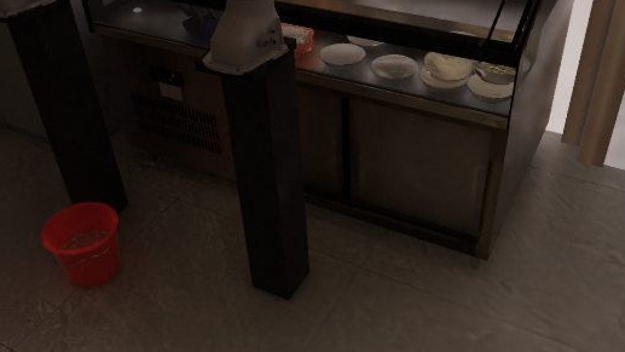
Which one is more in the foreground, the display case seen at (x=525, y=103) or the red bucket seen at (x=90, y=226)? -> The display case.
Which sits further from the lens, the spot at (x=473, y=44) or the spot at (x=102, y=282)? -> The spot at (x=102, y=282).
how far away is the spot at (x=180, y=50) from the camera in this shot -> Approx. 2.13 m.
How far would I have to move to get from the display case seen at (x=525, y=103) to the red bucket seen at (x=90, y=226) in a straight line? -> Approx. 1.50 m.
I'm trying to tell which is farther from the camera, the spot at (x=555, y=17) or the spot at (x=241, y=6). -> The spot at (x=555, y=17).
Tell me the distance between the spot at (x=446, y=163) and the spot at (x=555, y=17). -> Approx. 0.56 m.
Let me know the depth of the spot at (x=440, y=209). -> Approx. 2.10 m.
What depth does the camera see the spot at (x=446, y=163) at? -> Approx. 1.98 m.
